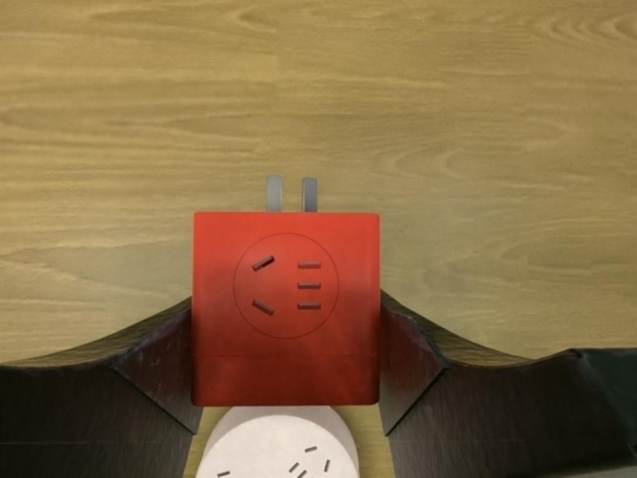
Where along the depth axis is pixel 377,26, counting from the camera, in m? 0.227 metres.
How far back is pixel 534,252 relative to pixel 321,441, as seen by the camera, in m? 0.036 metres.
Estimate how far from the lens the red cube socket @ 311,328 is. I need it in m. 0.101 metres.
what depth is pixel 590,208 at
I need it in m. 0.231 metres.
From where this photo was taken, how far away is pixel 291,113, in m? 0.224 metres.
